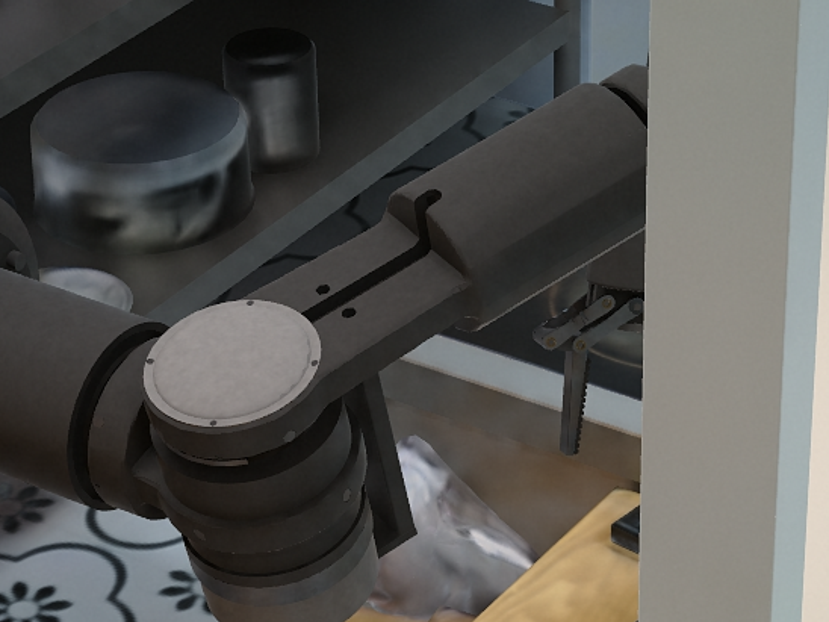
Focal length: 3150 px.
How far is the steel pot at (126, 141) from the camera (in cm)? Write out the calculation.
Real size ~ 26.9 cm
Edge pixels: (33, 167), (249, 158)
Apparent size = sqrt((249 - 33)**2 + (167 - 158)**2) = 216 px
Distance from the camera = focal length * real size / apparent size = 3150 * 26.9 / 216 = 392.3 cm
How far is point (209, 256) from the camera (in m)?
3.90
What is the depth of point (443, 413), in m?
2.56
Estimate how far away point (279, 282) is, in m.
1.58
